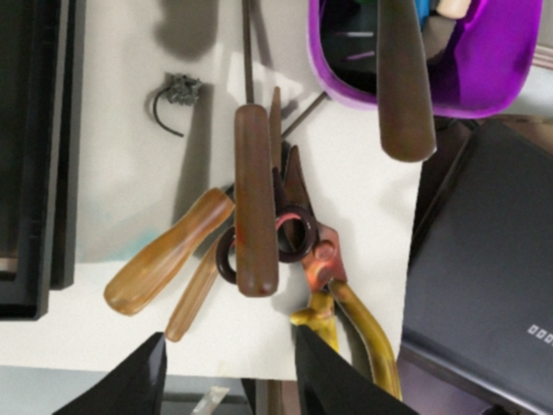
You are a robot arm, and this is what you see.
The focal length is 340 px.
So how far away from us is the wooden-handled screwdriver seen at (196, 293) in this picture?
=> roughly 22.2 centimetres
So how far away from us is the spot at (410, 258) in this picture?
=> roughly 32.8 centimetres
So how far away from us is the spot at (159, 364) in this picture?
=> roughly 9.7 centimetres
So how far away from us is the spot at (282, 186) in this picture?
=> roughly 23.3 centimetres
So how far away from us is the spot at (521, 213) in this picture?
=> roughly 34.4 centimetres
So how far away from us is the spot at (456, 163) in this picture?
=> roughly 34.1 centimetres
